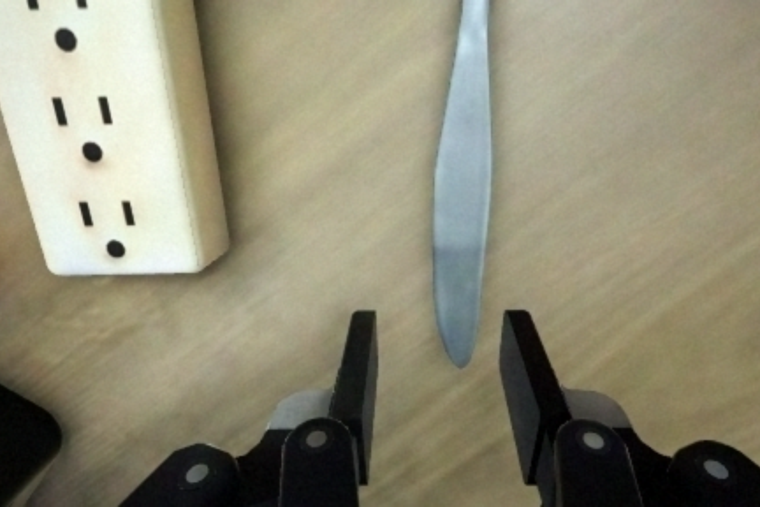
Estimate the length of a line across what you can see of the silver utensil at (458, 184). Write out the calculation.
Actual span ≈ 2.0 cm
Endpoints: (433, 184), (492, 184)
Span in pixels = 492 - 433 = 59 px
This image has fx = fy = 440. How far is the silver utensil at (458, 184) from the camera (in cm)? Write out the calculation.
Depth = focal length × actual span / span in pixels = 440 × 2.0 / 59 = 14.9 cm
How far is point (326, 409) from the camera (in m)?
0.090
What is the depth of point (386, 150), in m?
0.152
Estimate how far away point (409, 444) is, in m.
0.190
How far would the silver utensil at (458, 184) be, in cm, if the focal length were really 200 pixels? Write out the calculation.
Depth = focal length × actual span / span in pixels = 200 × 2.0 / 59 = 6.8 cm
